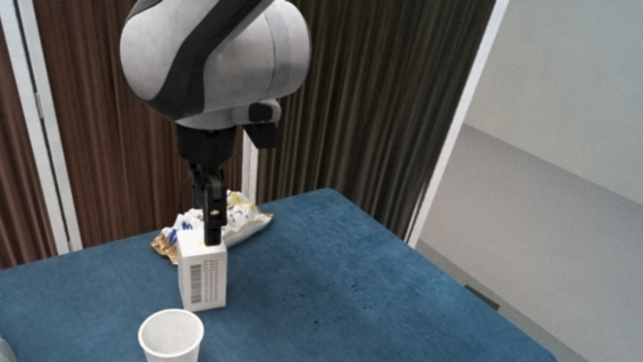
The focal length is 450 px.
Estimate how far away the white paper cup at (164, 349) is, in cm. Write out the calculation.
Actual span: about 7.2 cm
Opposite edges: (140, 344), (197, 357)
Apparent span = sqrt((197 - 140)^2 + (357 - 344)^2) = 58 px
Depth = focal length * actual span / apparent span = 450 * 7.2 / 58 = 55.9 cm
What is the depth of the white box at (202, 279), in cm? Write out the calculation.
Actual span: about 12.4 cm
Opposite edges: (201, 228), (204, 309)
Apparent span = sqrt((204 - 201)^2 + (309 - 228)^2) = 81 px
Depth = focal length * actual span / apparent span = 450 * 12.4 / 81 = 68.9 cm
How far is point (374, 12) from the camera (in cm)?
107.9
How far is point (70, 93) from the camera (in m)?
0.836
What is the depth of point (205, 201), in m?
0.574
